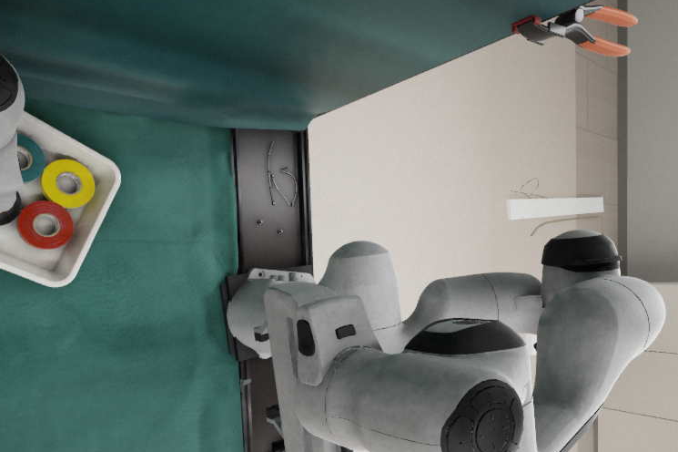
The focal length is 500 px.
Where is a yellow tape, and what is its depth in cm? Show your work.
Location: (73, 200)
Opposite edges: (57, 204), (78, 162)
Span in the image = sqrt((78 - 57)**2 + (204 - 162)**2) = 47 px
Physical span ~ 7.6 cm
Distance = focal length * physical span / span in the image = 500 * 7.6 / 47 = 80.9 cm
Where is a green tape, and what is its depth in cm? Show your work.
Location: (36, 156)
Opposite edges: (28, 137), (35, 179)
Span in the image = sqrt((35 - 28)**2 + (179 - 137)**2) = 43 px
Physical span ~ 6.3 cm
Distance = focal length * physical span / span in the image = 500 * 6.3 / 43 = 73.3 cm
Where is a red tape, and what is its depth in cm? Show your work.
Location: (23, 220)
Opposite edges: (45, 200), (45, 249)
Span in the image = 249 - 200 = 49 px
Physical span ~ 7.6 cm
Distance = focal length * physical span / span in the image = 500 * 7.6 / 49 = 77.6 cm
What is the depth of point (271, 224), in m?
1.067
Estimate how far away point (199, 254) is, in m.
0.964
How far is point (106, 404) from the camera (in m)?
0.863
